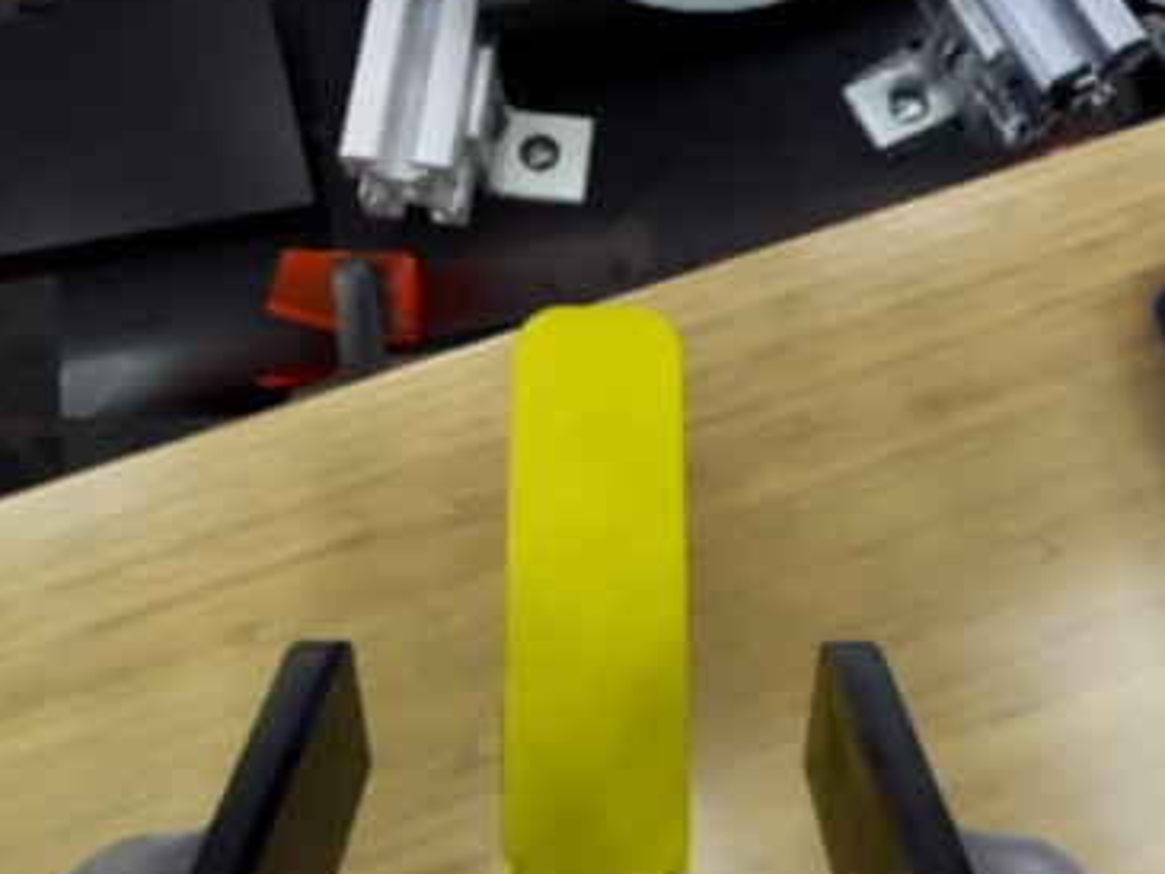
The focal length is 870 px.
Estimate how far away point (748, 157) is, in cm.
33.7
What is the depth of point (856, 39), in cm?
34.9
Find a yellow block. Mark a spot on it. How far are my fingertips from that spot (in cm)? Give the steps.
Where the fingertips would meet: at (588, 686), depth ≈ 11.8 cm
Yellow block: at (614, 776), depth ≈ 13.0 cm
Ahead = object depth - fingertip depth = 13.0 - 11.8 = 1.2 cm
Right of the fingertips ≈ 0.4 cm
Down from the fingertips ≈ 1.6 cm
Total distance = √(ahead² + right² + down²) = √(1.2² + 0.4² + 1.6²) = 2.0 cm
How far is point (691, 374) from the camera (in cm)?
24.5
